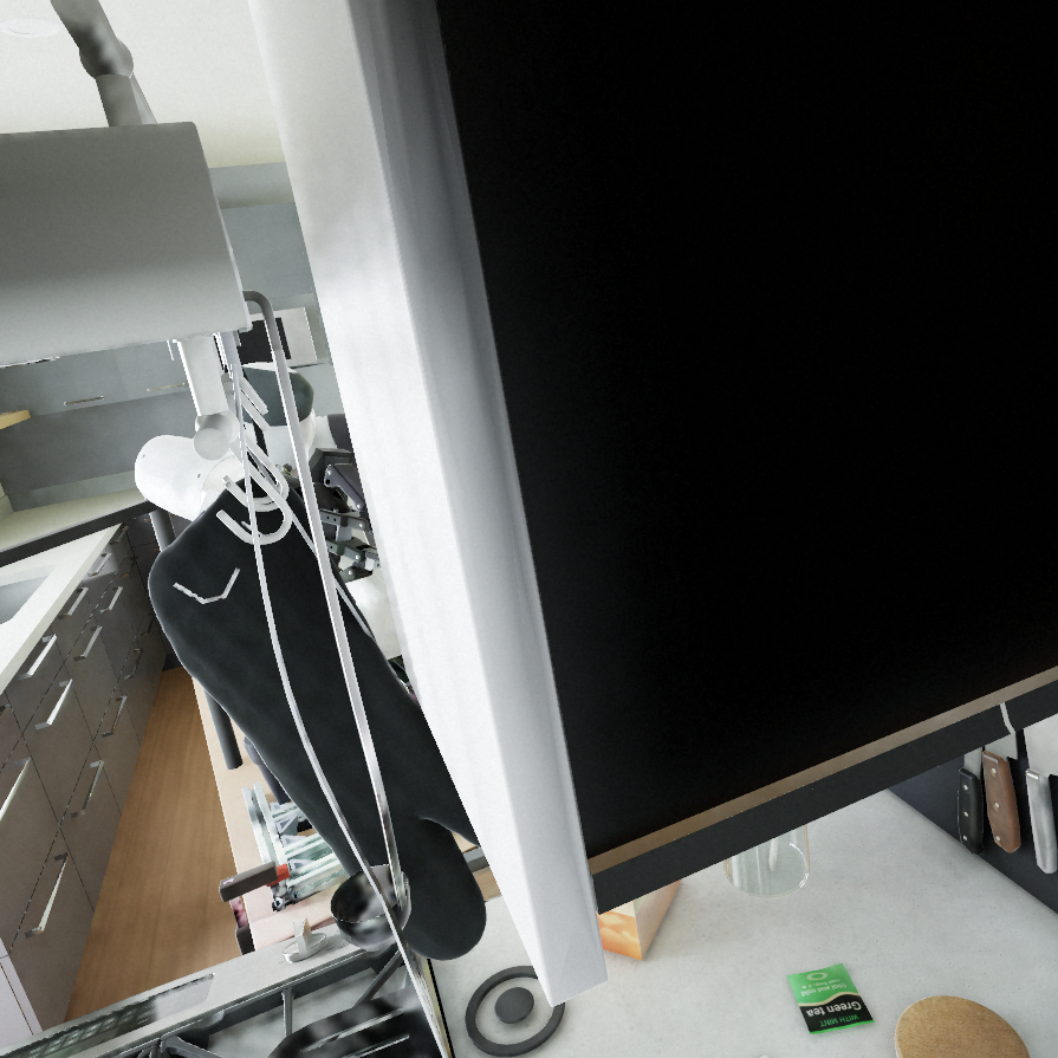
Query: The green packet less wide than 12cm?
Result: yep
Query: Distance, the cleaver seen at (1057, 732) to the hanging ladle seen at (393, 871) in centimetres? No need to be exact.
Result: 70
Query: Which lies at the greater depth: the hanging ladle seen at (393, 871) or the cleaver?
Result: cleaver
Query: Quick one: depth of the green packet in centimetres? No need to be exact.
Result: 83
